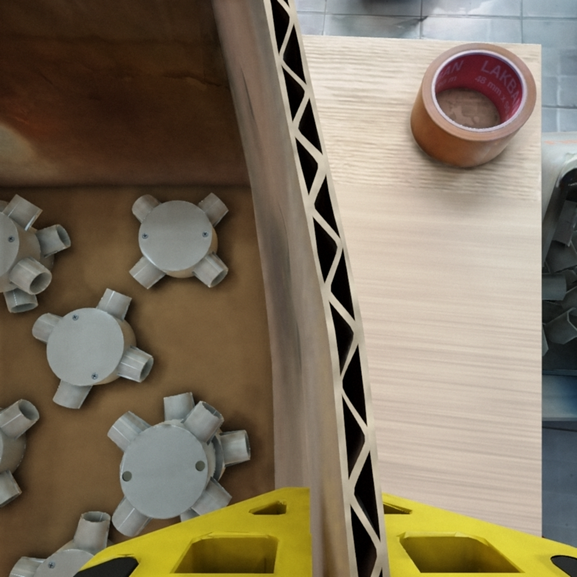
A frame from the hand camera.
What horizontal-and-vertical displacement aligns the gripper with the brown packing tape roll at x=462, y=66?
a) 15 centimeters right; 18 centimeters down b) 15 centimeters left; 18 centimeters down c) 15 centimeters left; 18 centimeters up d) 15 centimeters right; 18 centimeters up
d
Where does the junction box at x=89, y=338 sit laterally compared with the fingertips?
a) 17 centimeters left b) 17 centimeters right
a
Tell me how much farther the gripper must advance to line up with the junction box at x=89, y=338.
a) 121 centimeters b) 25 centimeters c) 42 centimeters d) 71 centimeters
b
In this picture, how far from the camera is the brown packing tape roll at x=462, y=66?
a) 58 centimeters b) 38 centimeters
b
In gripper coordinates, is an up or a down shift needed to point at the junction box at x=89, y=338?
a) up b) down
b
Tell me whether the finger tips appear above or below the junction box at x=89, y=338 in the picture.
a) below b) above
a
